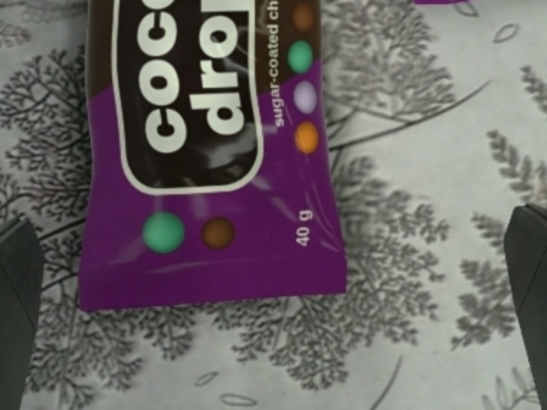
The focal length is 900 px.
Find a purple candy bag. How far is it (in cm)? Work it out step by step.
Location: (246, 111)
Endpoints: (86, 101), (322, 101)
Size in the image = 322 - 86 = 236 px
Physical size ≈ 5.4 cm
Distance from the camera = focal length * physical size / size in the image = 900 * 5.4 / 236 = 20.6 cm
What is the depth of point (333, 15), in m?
0.22
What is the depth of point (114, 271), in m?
0.21
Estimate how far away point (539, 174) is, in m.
0.23
